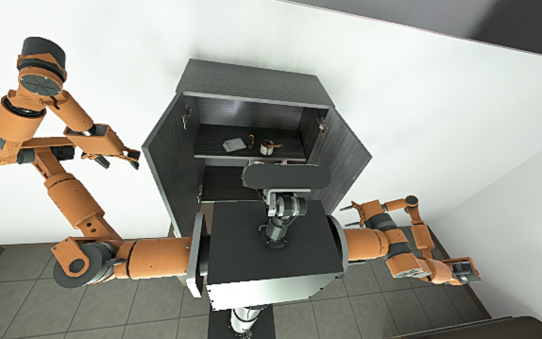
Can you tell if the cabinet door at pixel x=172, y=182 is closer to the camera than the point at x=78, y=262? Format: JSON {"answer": false}
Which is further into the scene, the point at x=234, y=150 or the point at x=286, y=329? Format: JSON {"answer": "point at x=286, y=329"}
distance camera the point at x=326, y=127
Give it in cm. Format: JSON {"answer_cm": 82.3}
